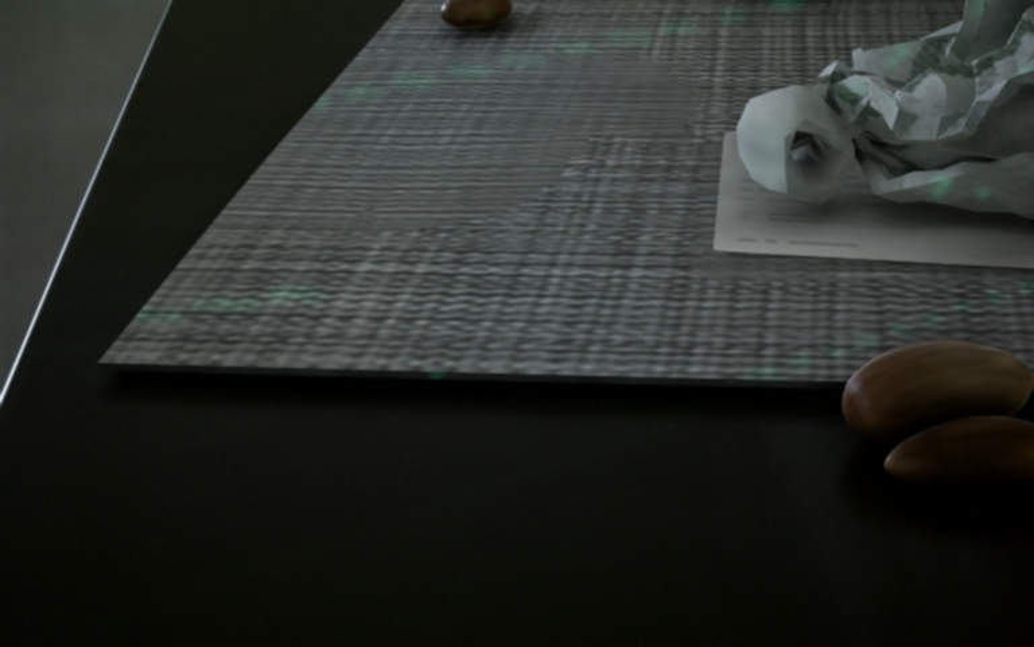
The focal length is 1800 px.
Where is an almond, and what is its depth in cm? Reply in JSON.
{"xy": [988, 386], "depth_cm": 19.9}
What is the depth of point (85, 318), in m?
0.25
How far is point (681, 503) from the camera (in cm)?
19.4
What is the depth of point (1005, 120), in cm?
26.4
